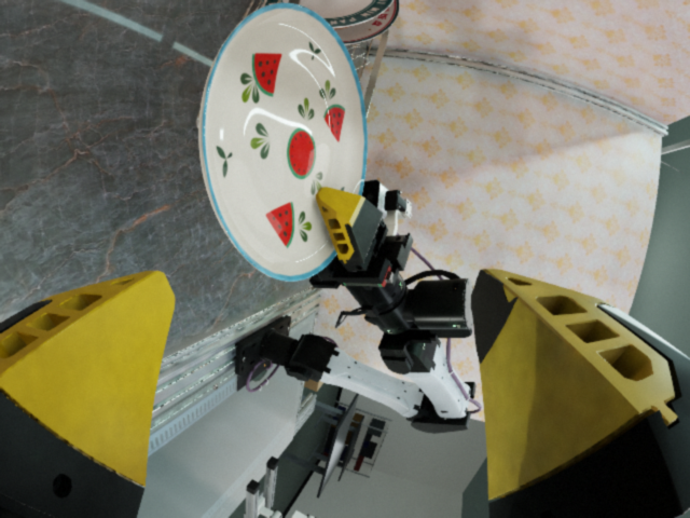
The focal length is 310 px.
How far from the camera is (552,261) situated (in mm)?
706

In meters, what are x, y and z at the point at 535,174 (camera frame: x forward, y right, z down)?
(0.693, 0.500, -0.223)

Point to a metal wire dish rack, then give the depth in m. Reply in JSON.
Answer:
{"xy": [371, 87], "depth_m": 0.532}

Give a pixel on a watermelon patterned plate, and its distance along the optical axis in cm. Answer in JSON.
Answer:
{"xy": [253, 152], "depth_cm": 18.1}

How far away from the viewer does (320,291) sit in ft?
2.980

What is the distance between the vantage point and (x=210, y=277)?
16.64 inches

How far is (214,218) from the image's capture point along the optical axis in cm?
39.9

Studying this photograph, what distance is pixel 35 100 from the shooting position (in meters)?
0.132

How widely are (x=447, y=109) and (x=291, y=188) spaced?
2.305ft

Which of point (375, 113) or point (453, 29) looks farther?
point (375, 113)

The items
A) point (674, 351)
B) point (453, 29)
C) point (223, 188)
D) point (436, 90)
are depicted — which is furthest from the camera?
point (436, 90)

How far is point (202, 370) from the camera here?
44.6 centimetres

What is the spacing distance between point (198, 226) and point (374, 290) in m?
0.241

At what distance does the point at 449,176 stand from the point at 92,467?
843 mm

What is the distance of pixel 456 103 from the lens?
2.404 feet

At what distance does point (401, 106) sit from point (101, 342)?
2.871ft

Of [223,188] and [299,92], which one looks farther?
[299,92]

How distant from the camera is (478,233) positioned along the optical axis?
2.513 feet

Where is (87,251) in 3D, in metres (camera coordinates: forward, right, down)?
(0.225, -0.244, -0.007)
